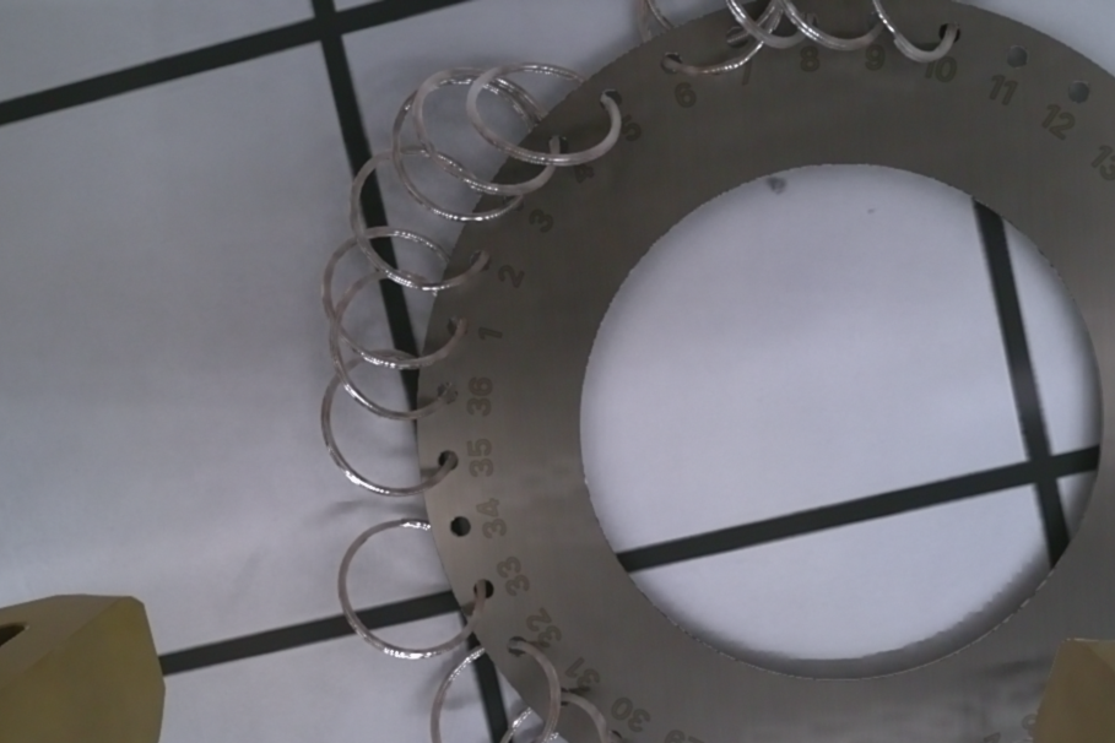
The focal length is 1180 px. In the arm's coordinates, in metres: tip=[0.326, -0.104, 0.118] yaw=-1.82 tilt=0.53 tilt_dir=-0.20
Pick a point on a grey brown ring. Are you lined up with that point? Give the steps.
Grey brown ring: pixel (541, 325)
Going straight down, the gripper lands at: (629, 517)
Gap right in the picture ≈ -0.015 m
Gap up in the picture ≈ 0.032 m
Picture right, in the arm's axes = (cos(yaw), sin(yaw)) = (cos(-1.82), sin(-1.82)) = (-0.247, -0.969)
Picture up, in the arm's axes = (-sin(yaw), cos(yaw)) = (0.969, -0.247)
Move = gap right · picture right + gap up · picture up = -0.015 · (-0.247, -0.969) + 0.032 · (0.969, -0.247) = (0.035, 0.007) m
Target = tip + move = (0.326, -0.104) + (0.035, 0.007) = (0.361, -0.097) m
Distance to move = √(0.035² + 0.007²) = 0.036 m
Lined up (within 0.02 m)? 0.036 ≥ 0.02, so no
